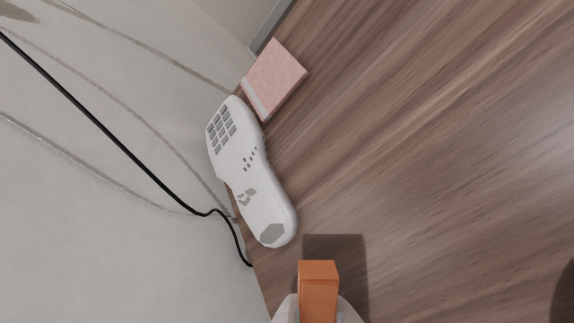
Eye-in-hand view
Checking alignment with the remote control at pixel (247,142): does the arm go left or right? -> left
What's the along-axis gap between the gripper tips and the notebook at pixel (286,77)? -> 16.1 cm
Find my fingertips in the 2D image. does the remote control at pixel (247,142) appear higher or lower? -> higher
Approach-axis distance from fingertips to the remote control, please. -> 14.2 cm
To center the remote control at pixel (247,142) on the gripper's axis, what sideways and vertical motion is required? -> left 4.9 cm, then up 4.6 cm
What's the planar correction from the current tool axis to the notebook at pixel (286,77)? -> left 0.5 cm, then up 11.5 cm
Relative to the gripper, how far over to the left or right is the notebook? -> left 0.5 cm
